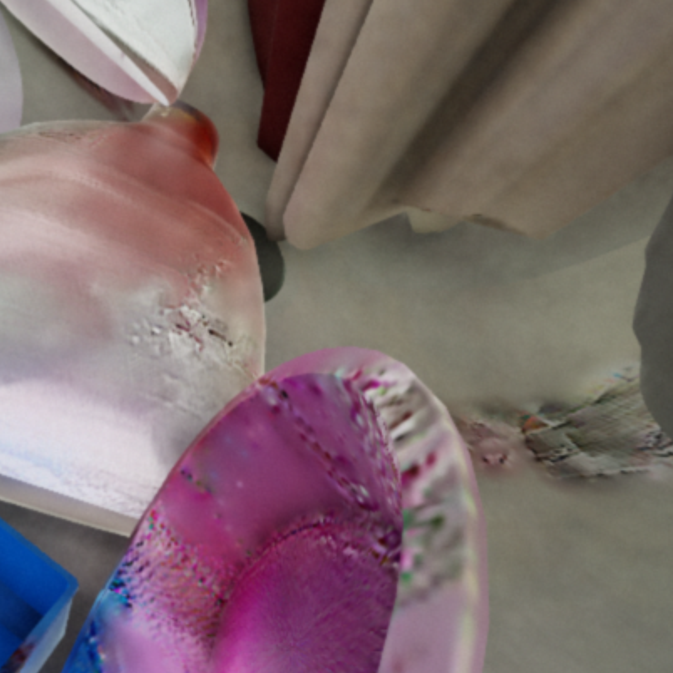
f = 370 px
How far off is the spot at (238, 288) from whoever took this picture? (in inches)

Depth: 4.2 inches.

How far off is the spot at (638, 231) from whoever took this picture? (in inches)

Depth: 9.4 inches.

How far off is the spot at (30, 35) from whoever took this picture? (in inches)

Depth: 6.4 inches.

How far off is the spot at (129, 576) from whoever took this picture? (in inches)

Depth: 2.2 inches.

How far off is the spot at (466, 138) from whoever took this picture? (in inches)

Depth: 5.9 inches.

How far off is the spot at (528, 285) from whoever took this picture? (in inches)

Depth: 9.6 inches.

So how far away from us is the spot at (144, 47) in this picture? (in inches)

Close to 4.4 inches.

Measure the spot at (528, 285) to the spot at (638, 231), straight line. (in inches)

Just about 1.7 inches.

